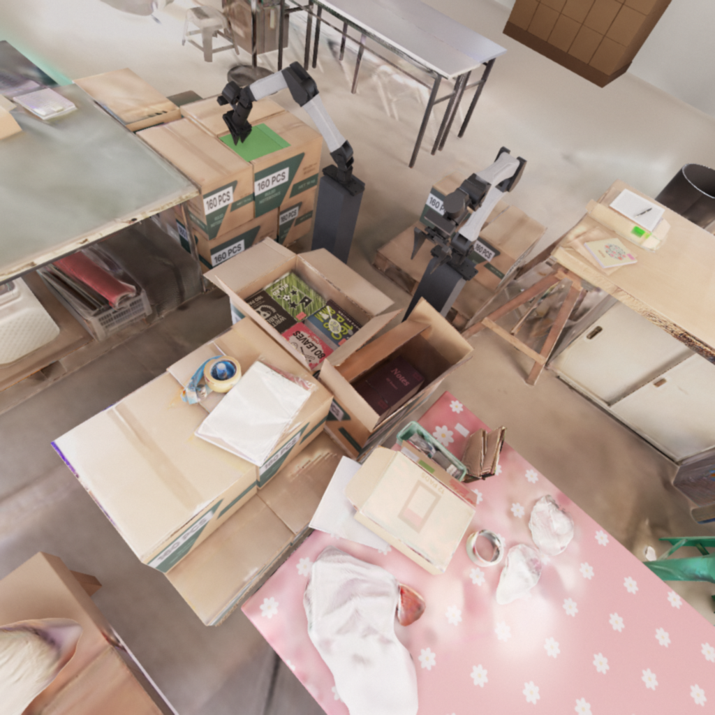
What's the z-distance of the closed carton at [149, 440] from the camera?

46.6 inches.

What depth would a depth sensor at the camera report for the white flat packet at [271, 413]?

49.8 inches from the camera.

The spot at [330, 262] — depth?

Approximately 68.3 inches.

